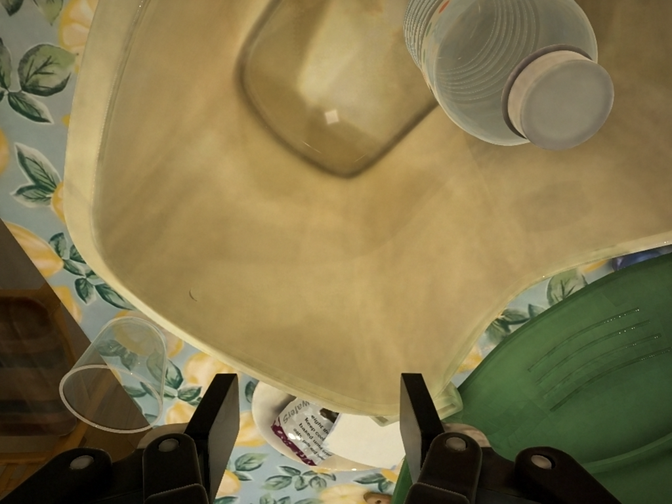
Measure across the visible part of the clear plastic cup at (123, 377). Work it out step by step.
True size ≈ 9.3 cm
Edges: (87, 349), (162, 407)
Apparent size = √((162 - 87)² + (407 - 349)²) = 95 px
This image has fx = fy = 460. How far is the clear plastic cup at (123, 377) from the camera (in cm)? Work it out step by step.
Distance from the camera = focal length × true size / apparent size = 460 × 9.3 / 95 = 45.0 cm
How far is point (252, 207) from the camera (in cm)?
30.4
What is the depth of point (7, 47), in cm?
35.0
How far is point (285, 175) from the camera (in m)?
0.355
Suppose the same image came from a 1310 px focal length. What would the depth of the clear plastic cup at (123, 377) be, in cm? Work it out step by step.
Distance from the camera = focal length × true size / apparent size = 1310 × 9.3 / 95 = 128.2 cm
